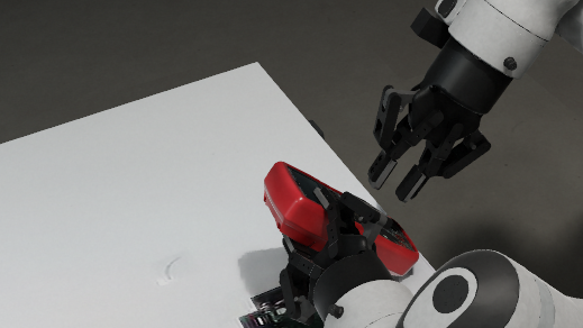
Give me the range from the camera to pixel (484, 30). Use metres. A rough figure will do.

About 0.9 meters from the camera.

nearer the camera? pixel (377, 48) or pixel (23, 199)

Pixel (23, 199), I think.

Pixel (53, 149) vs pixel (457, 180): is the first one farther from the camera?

no

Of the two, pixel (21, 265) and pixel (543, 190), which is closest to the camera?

Pixel (21, 265), I think.

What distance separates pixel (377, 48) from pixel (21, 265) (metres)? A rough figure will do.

1.8 meters or so.

